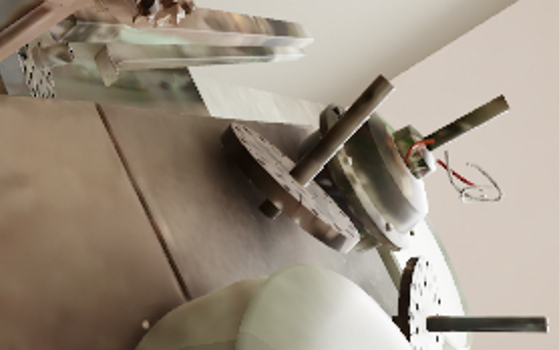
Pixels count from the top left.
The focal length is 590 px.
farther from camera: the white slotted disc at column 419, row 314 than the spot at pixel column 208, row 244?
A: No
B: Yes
B
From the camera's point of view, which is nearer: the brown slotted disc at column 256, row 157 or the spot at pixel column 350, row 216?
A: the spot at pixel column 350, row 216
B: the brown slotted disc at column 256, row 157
B
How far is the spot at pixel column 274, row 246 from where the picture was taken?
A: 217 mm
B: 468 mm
B
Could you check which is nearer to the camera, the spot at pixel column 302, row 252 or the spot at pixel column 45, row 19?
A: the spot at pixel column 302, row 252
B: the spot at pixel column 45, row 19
B
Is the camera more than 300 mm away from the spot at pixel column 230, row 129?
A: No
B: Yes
B
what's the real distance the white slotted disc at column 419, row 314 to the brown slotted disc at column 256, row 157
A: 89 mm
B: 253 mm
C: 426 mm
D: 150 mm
B
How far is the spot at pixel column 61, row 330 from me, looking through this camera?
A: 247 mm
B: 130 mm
A
